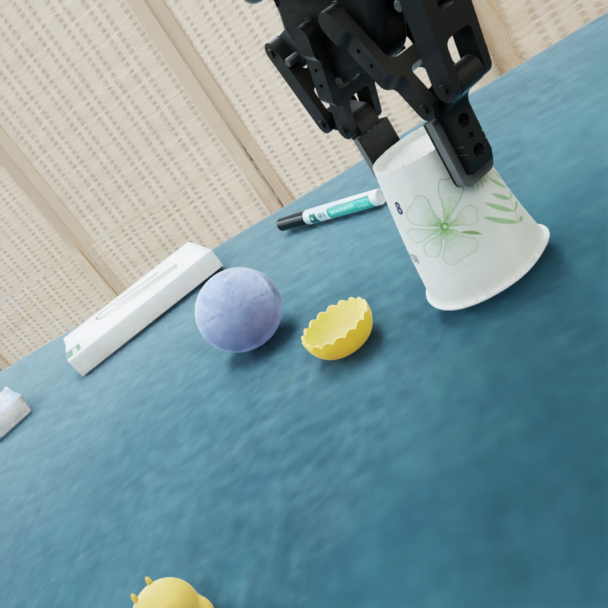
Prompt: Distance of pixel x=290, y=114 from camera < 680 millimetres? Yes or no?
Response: No.

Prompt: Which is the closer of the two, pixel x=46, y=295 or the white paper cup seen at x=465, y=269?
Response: The white paper cup seen at x=465, y=269.

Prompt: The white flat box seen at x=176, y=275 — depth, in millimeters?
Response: 690 millimetres.

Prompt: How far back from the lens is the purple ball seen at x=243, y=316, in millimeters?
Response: 436 millimetres.

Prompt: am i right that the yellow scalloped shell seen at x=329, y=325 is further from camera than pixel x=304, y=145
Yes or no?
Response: No.

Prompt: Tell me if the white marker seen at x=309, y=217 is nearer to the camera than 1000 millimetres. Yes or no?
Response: Yes.

